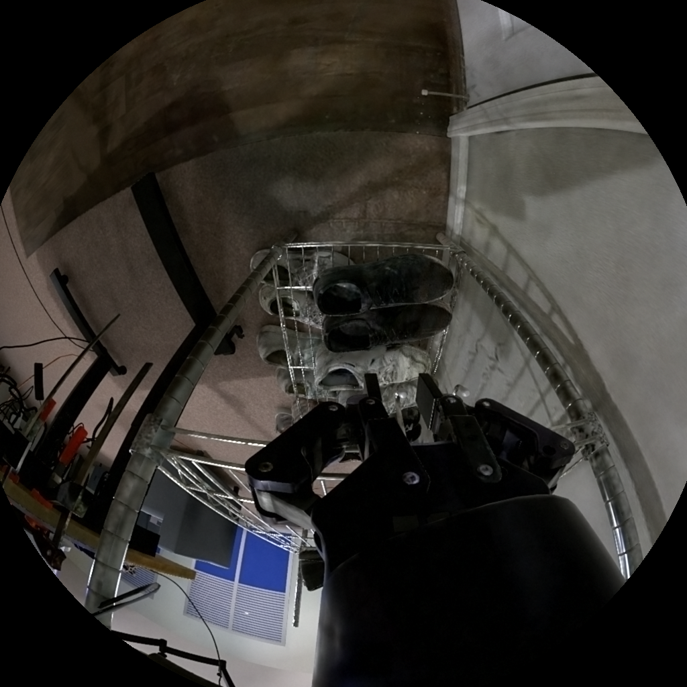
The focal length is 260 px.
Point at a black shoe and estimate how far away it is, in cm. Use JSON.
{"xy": [353, 290], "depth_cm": 50.0}
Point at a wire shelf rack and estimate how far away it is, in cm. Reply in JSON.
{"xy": [586, 425], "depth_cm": 14.2}
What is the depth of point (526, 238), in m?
0.276
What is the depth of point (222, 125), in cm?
40.8
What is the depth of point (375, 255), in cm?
62.9
